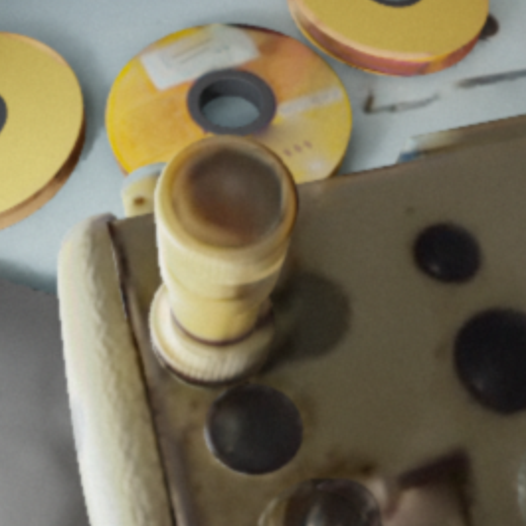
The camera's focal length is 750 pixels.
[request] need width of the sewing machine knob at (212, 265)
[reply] Maybe 1.3 cm.
